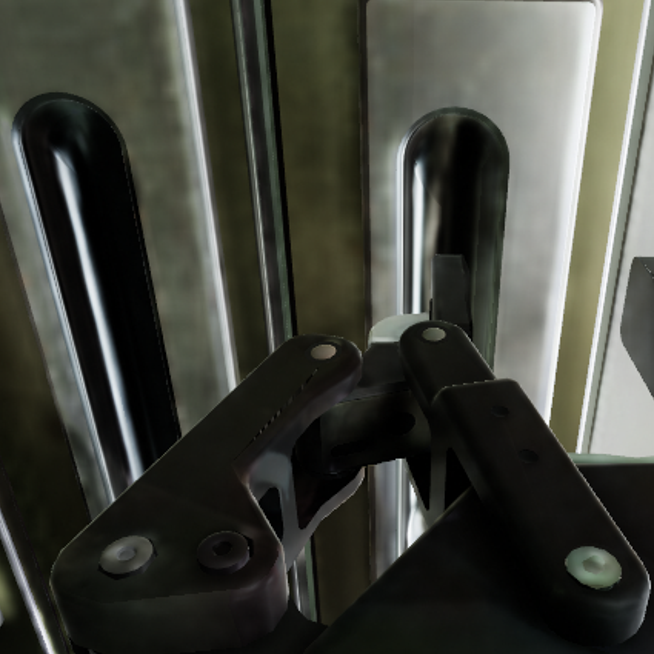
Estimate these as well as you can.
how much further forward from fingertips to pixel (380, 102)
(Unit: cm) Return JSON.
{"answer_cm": 1.3}
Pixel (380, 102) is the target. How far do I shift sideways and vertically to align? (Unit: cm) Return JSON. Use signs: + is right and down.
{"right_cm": -3.8, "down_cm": -4.1}
